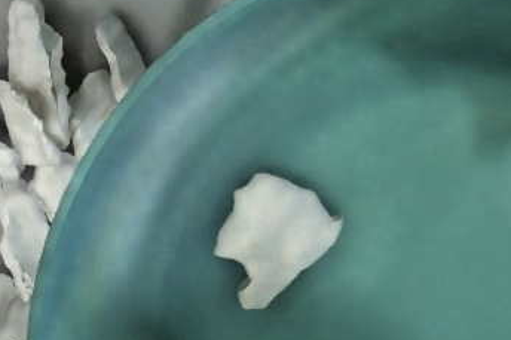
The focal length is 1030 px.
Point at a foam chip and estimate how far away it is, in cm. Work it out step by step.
Location: (278, 218)
Edge pixels: (233, 196), (299, 270)
Apparent size = sqrt((299 - 233)**2 + (270 - 196)**2) = 99 px
Actual size ~ 2.5 cm
Depth = focal length * actual size / apparent size = 1030 * 2.5 / 99 = 26.0 cm
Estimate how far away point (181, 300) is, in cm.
25.4
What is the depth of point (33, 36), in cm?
23.5
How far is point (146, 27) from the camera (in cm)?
24.9
